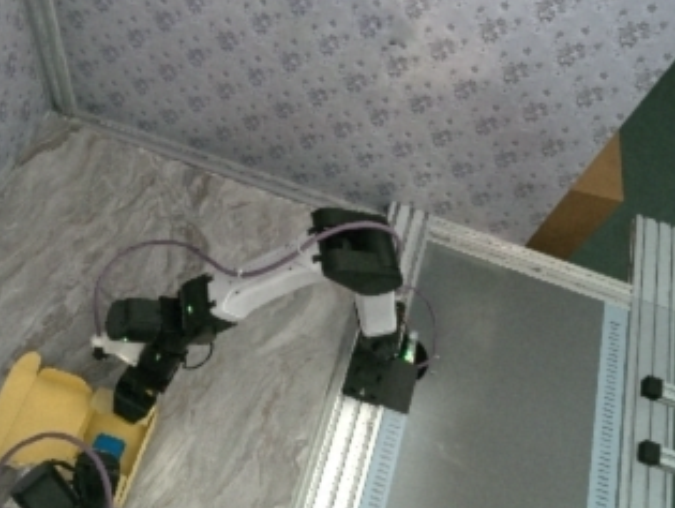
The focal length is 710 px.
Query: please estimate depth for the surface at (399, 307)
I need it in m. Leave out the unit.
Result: 1.32
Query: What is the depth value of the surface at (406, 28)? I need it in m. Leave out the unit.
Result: 1.06
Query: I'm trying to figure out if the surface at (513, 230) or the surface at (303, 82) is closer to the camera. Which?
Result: surface at (303, 82)
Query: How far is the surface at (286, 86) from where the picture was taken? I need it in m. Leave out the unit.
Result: 1.25
